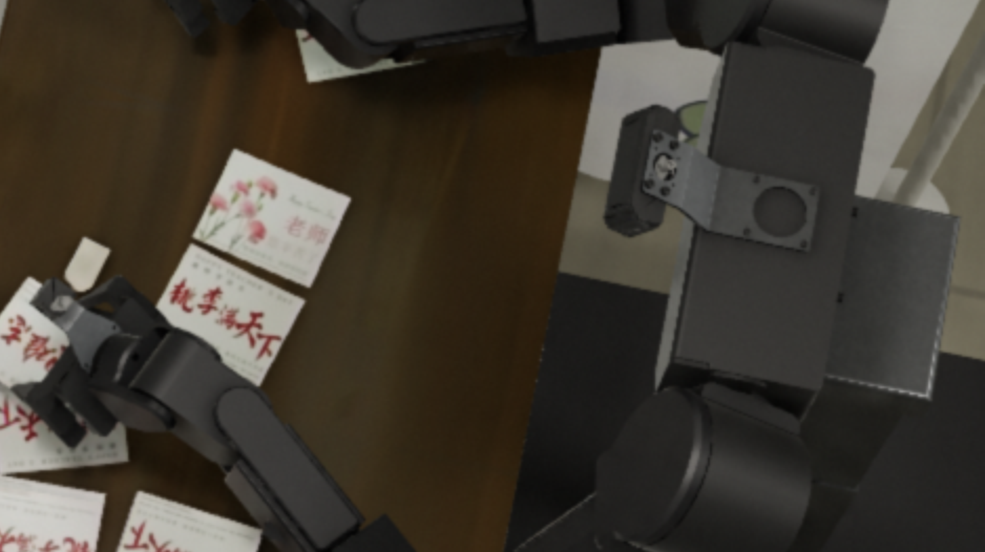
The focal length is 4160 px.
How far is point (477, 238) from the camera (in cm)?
358.7
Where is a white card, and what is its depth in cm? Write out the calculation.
Position in the image: (259, 194)
Edges: (213, 193), (329, 242)
Apparent span = √((329 - 213)² + (242 - 193)²) = 126 px
Real span ≈ 10.9 cm
Depth = focal length × real span / apparent span = 4160 × 10.9 / 126 = 359.9 cm
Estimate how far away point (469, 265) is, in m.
3.58
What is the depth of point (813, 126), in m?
3.09
